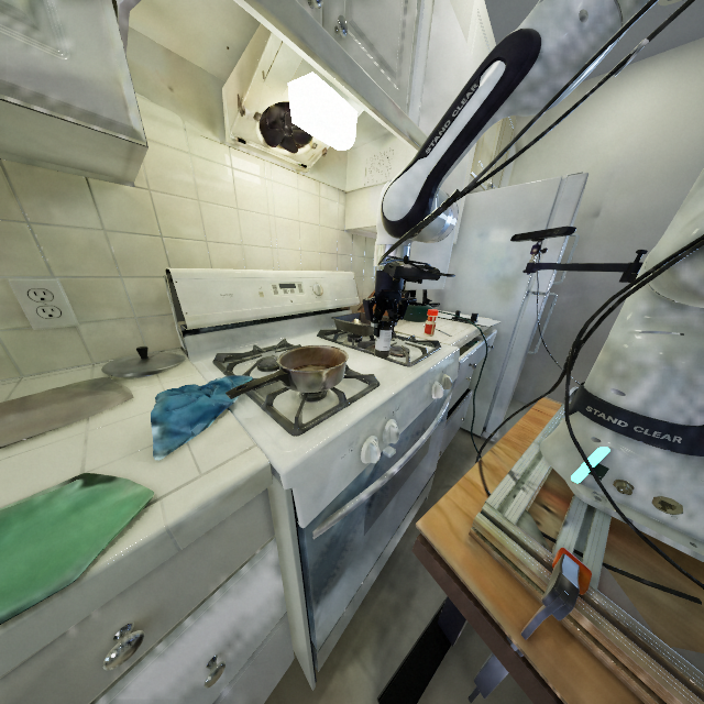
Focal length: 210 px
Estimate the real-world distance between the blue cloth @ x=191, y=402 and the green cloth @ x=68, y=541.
19.6 cm.

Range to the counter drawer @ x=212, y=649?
35.8 cm.

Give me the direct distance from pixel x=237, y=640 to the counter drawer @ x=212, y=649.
6.2 cm.

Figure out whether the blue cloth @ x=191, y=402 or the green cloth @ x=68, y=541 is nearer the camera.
The green cloth.

